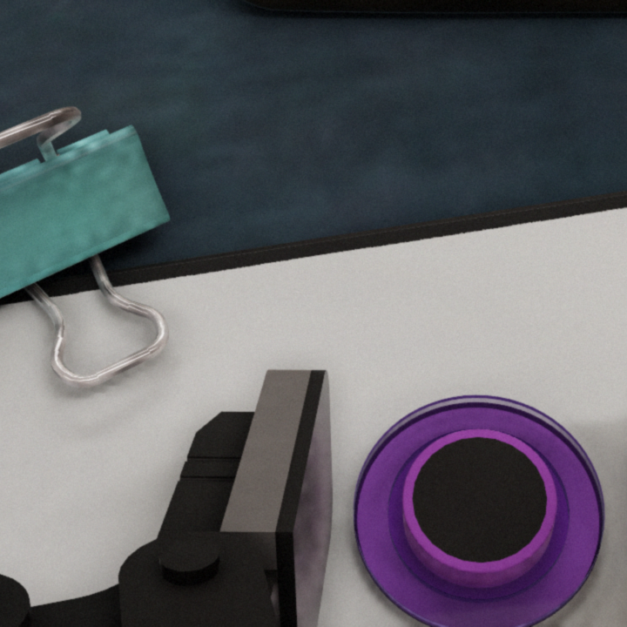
Do I correct left or right to get aligned with the teal binder clip at pixel [120, 199]?
left
What's the remaining forward stroke to the teal binder clip at pixel [120, 199] (cm)?
3.6
In this wrist-cam shot, should you move up or down to point straight at the teal binder clip at pixel [120, 199]?
up
